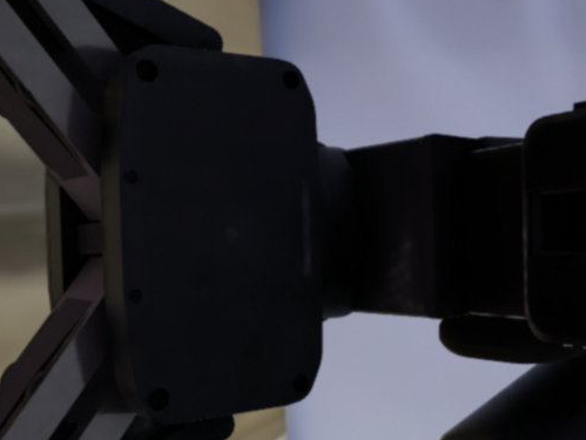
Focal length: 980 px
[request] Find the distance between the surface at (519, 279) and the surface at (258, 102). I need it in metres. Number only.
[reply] 0.069
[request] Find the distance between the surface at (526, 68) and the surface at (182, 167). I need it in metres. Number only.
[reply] 0.327
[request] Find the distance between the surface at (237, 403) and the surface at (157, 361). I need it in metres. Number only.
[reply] 0.021
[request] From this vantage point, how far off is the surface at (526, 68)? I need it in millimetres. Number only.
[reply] 495
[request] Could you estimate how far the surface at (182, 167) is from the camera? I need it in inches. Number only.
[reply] 8.2
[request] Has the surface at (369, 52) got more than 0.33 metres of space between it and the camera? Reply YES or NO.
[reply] YES
